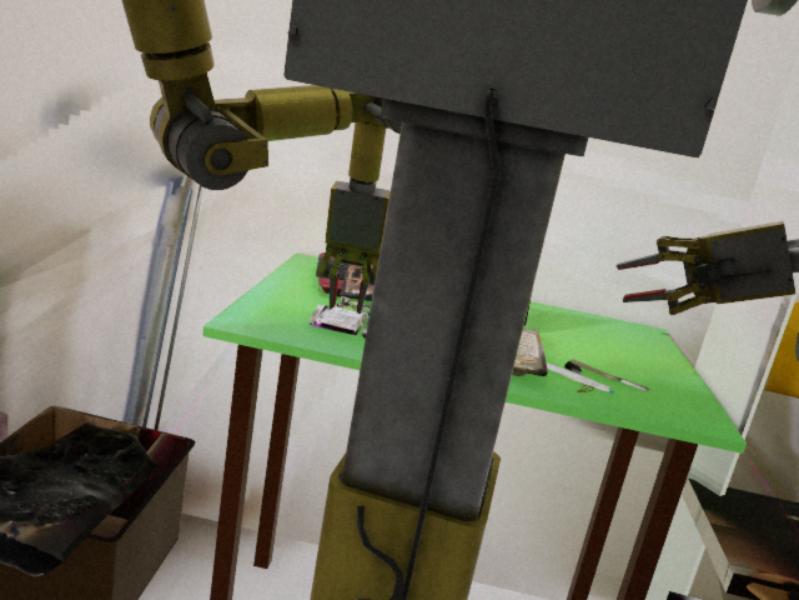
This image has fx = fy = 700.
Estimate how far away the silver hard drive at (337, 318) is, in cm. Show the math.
Real size ≈ 8.7 cm
Edges: (312, 314), (363, 324)
Apparent size = √((363 − 312)² + (324 − 314)²) = 52 px
Depth = focal length × real size / apparent size = 700 × 8.7 / 52 = 117.1 cm
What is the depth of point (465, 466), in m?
0.584
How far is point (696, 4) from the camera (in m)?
0.439
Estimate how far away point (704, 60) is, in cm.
44.6
